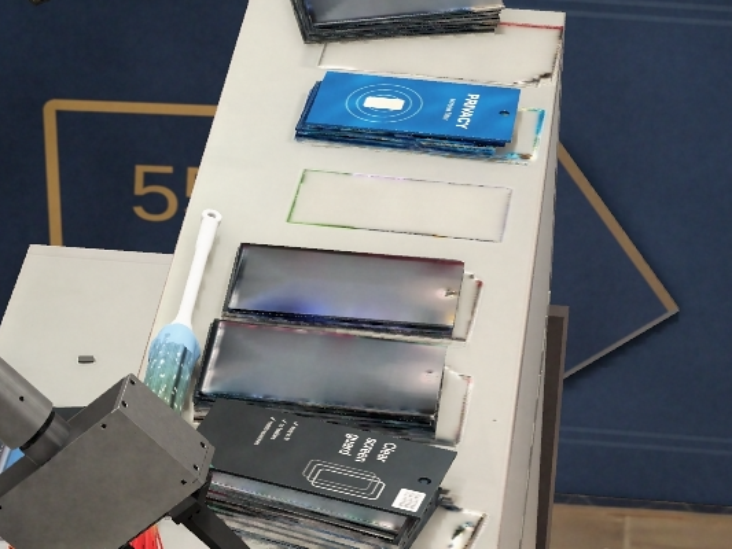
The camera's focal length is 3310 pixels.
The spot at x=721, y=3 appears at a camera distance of 407 centimetres.
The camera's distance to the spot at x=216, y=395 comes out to 263 centimetres.
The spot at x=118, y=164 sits 423 centimetres from the camera.
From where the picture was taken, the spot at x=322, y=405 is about 262 centimetres away.
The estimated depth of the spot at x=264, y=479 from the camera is 251 centimetres.
